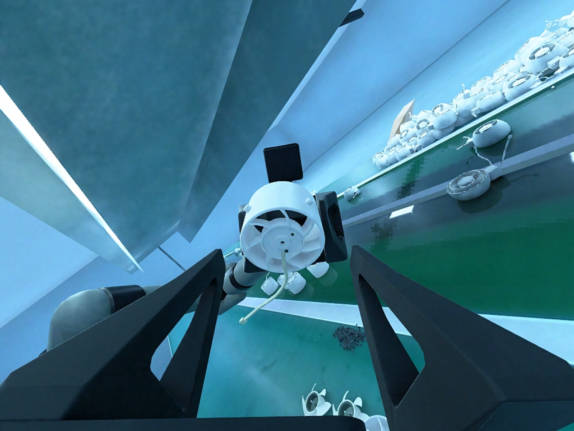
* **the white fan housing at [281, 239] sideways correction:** Left: 0.003 m
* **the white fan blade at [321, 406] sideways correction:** Right: 0.045 m
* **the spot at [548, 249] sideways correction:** Right: 0.295 m
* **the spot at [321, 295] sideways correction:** Right: 0.081 m
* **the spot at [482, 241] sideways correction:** Right: 0.281 m
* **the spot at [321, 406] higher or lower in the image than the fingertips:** Lower
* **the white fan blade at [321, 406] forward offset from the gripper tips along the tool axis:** 0.017 m
